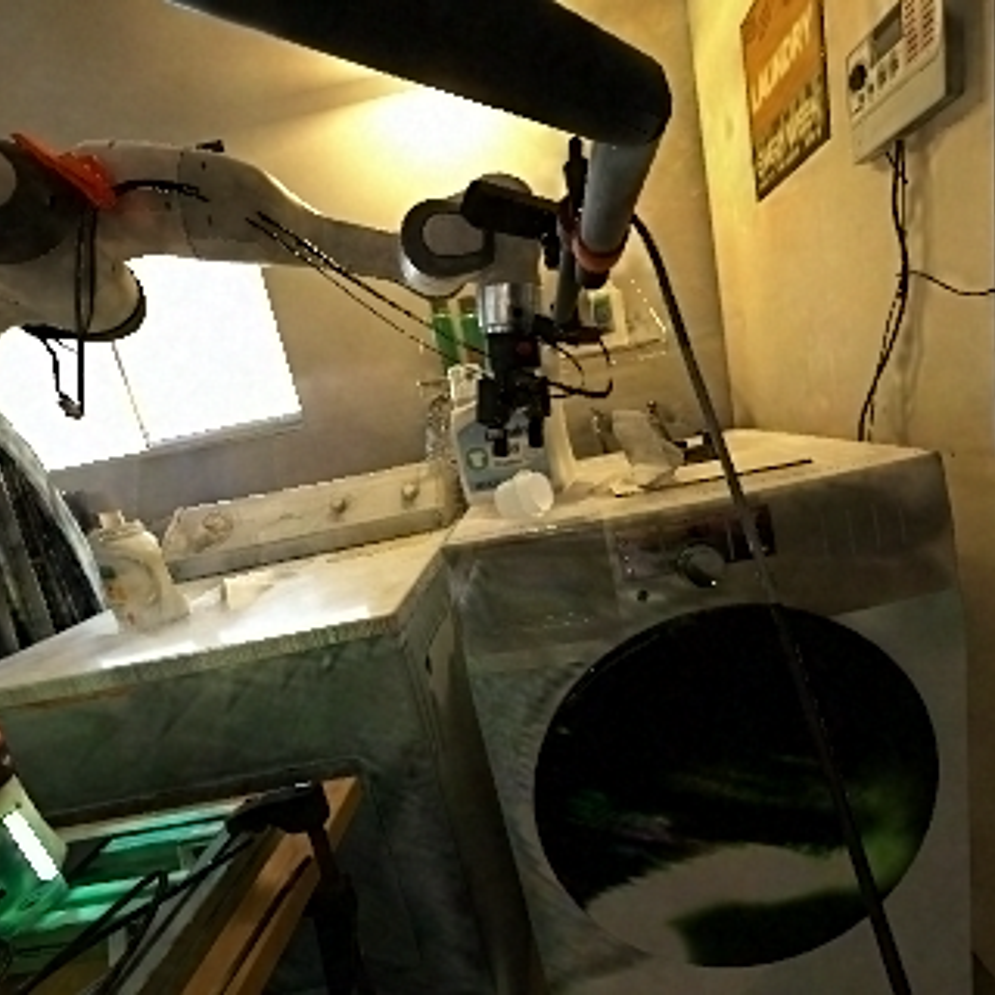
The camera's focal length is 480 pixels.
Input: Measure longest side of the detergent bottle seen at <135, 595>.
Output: Around 23.4 cm long.
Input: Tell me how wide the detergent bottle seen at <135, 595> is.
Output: I'd put it at 10.7 cm.
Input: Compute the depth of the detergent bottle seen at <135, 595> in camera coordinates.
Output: Looks like 84.4 cm.
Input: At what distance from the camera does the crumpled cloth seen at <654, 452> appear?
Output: The depth is 74.3 cm.
